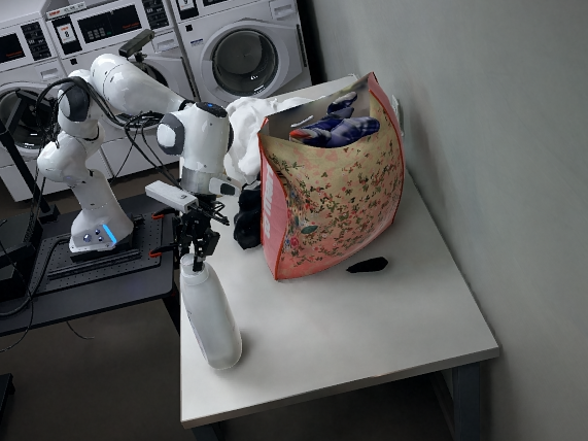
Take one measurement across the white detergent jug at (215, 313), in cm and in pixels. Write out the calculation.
Physical size ≈ 10.1 cm
Opposite edges: (190, 323), (230, 308)
Size in pixels = √((230 − 190)² + (323 − 308)²) = 43 px
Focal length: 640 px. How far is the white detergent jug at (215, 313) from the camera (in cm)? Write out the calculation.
Distance from the camera = focal length × physical size ÷ size in pixels = 640 × 10.1 ÷ 43 = 150.3 cm
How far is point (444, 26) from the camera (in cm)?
131.0
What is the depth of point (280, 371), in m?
1.550
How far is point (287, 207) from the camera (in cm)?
167.7
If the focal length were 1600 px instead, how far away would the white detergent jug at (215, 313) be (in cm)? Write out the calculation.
Distance from the camera = focal length × physical size ÷ size in pixels = 1600 × 10.1 ÷ 43 = 375.8 cm
